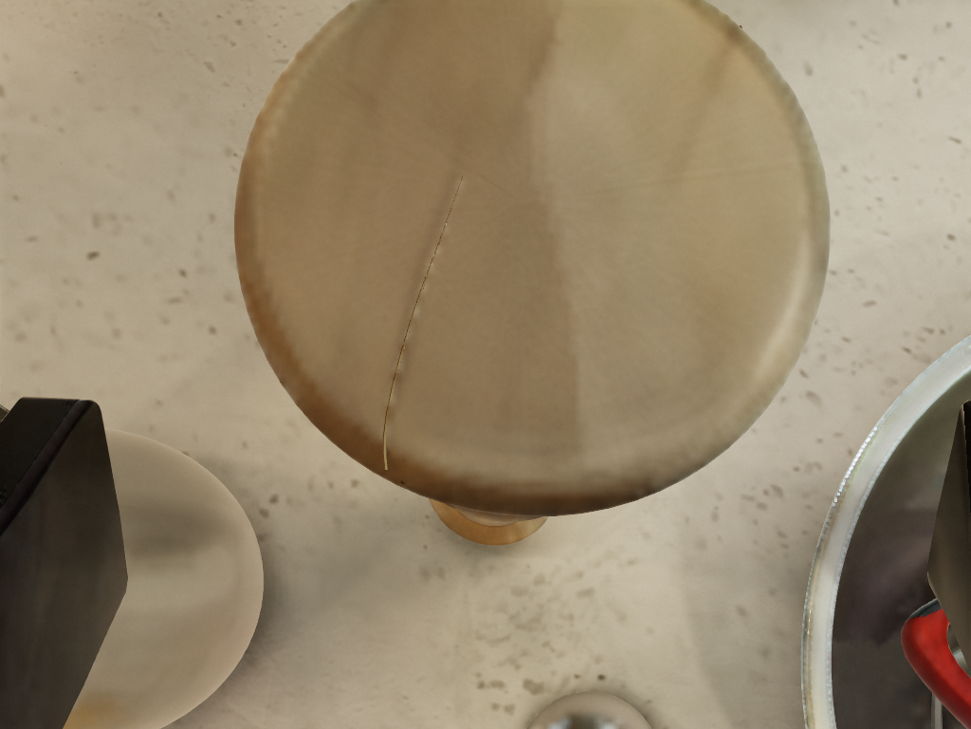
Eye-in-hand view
Depth-wise, along the approach, the spot at (x=405, y=630) lies in front of the fingers by 18 cm.
The approach depth from the fingertips to the spot at (x=953, y=237) is about 25 cm.
To line the gripper up with the spot at (x=557, y=577) in its own frame, it must move 16 cm down.
The approach-axis offset between the TCP and the spot at (x=557, y=577) is 19 cm.
